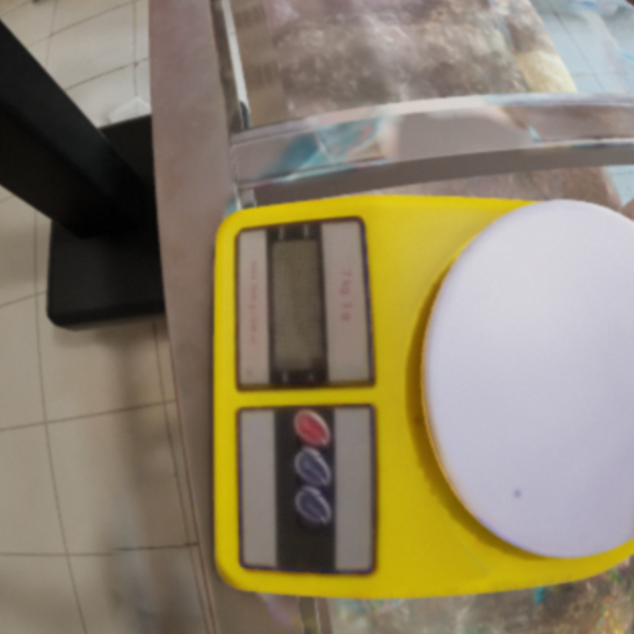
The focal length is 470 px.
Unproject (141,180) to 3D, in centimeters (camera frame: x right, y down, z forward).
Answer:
(-43.6, -35.1, 109.7)

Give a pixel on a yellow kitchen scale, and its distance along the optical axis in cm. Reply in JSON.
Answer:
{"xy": [471, 375], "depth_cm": 16.4}

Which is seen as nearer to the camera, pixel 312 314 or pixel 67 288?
pixel 312 314

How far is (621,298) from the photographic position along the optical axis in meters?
0.167

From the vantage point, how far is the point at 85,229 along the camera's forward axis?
1024 millimetres

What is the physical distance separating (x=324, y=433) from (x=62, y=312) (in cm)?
107.0

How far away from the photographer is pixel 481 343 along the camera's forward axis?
166 millimetres

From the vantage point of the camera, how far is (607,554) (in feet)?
0.526

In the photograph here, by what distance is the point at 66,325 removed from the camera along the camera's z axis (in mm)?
1066

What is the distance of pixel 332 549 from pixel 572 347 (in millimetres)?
122

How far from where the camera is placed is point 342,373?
0.182 metres

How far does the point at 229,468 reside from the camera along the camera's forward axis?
18.2 cm

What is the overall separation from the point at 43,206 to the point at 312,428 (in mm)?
949

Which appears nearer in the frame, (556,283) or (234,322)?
(556,283)

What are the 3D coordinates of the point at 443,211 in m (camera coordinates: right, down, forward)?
(0.054, -0.045, 0.192)

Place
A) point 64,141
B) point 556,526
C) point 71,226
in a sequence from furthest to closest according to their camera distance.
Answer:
point 71,226 → point 64,141 → point 556,526

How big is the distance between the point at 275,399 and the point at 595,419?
129 mm

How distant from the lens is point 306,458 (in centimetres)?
17.7
